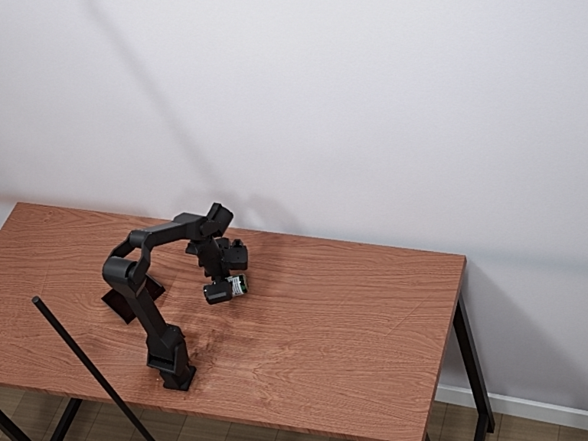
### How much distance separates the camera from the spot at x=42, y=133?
about 2.46 meters

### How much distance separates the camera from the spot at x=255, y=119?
about 2.08 meters

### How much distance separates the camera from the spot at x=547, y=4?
about 1.55 meters

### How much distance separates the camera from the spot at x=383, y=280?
about 2.20 meters

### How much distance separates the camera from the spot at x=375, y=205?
about 2.16 meters

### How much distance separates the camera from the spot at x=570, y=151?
about 1.80 meters

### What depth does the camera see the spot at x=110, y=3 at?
about 1.96 meters

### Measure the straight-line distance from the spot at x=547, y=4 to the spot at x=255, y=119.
about 0.75 meters

